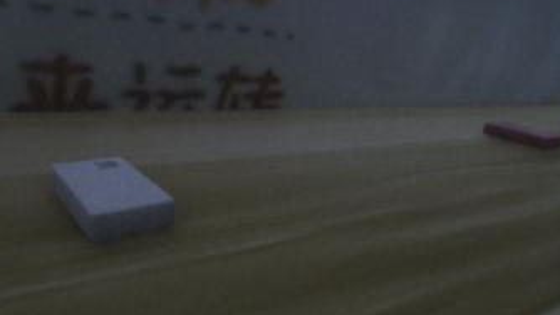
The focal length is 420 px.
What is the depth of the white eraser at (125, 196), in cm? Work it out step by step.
True span ≈ 3.0 cm
Edge pixels: (63, 203), (164, 192)
Apparent span = √((164 − 63)² + (203 − 192)²) = 102 px
Depth = focal length × true span / apparent span = 420 × 3.0 / 102 = 12.4 cm
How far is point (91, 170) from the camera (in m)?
0.136
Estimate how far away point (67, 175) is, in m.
0.130
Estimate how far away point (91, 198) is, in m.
0.116
